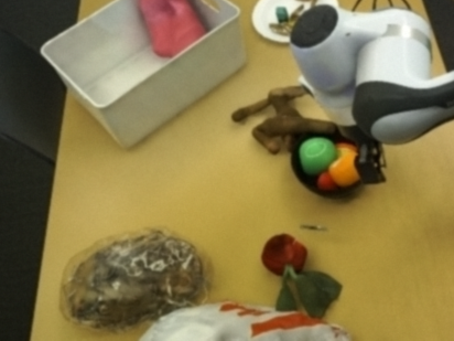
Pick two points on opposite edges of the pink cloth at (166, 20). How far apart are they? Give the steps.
Physical size ≈ 11.7 cm
Edge pixels: (150, 30), (191, 8)
Size in pixels = √((191 − 150)² + (30 − 8)²) = 47 px
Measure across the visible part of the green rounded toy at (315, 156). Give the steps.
Physical size ≈ 7.5 cm
Edge pixels: (300, 162), (335, 150)
Size in pixels = √((335 − 300)² + (162 − 150)²) = 37 px
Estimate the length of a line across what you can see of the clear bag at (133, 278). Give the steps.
Physical size ≈ 29.5 cm
Edge pixels: (58, 305), (209, 252)
Size in pixels = √((209 − 58)² + (305 − 252)²) = 160 px
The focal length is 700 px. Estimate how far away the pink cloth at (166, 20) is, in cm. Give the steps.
Depth = focal length × physical size / size in pixels = 700 × 11.7 / 47 = 174.3 cm
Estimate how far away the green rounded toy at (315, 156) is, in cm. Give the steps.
Depth = focal length × physical size / size in pixels = 700 × 7.5 / 37 = 141.9 cm
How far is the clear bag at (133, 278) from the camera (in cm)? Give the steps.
Depth = focal length × physical size / size in pixels = 700 × 29.5 / 160 = 129.1 cm
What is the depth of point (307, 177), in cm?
144.6
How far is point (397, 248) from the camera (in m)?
1.330
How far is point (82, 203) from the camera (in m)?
1.490
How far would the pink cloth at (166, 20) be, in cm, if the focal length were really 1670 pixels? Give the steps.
Depth = focal length × physical size / size in pixels = 1670 × 11.7 / 47 = 415.7 cm
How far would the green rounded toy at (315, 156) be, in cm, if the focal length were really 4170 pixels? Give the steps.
Depth = focal length × physical size / size in pixels = 4170 × 7.5 / 37 = 845.3 cm
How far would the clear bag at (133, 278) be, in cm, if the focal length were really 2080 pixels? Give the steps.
Depth = focal length × physical size / size in pixels = 2080 × 29.5 / 160 = 383.5 cm
